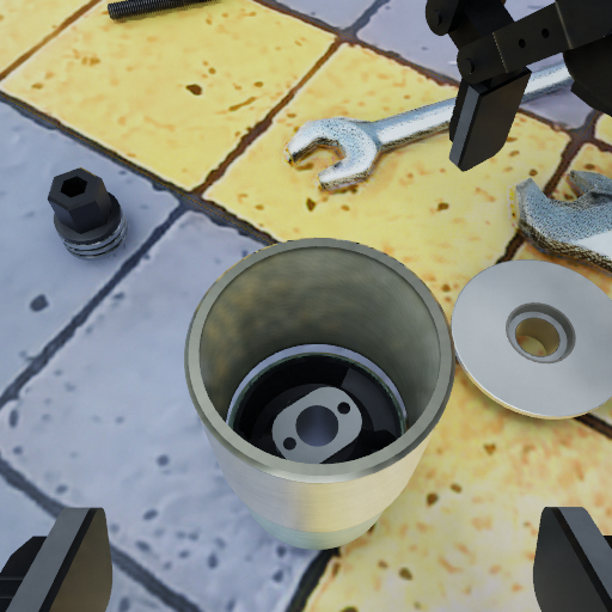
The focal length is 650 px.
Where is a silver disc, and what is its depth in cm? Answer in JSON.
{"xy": [485, 330], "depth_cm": 27.8}
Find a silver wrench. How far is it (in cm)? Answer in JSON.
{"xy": [420, 121], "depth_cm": 35.8}
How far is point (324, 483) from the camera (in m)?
0.150
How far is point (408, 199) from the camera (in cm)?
34.1
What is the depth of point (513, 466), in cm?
27.0
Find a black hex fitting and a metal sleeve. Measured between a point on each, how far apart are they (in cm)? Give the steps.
Black hex fitting: pixel (101, 226), depth ≈ 31.0 cm
Metal sleeve: pixel (262, 325), depth ≈ 20.9 cm
Offset across the image ≈ 9.4 cm
Depth offset = 31.0 - 20.9 = 10.1 cm
Straight-line distance = √(offset across the image² + depth offset²) = √(9.4² + 10.1²) = 13.8 cm
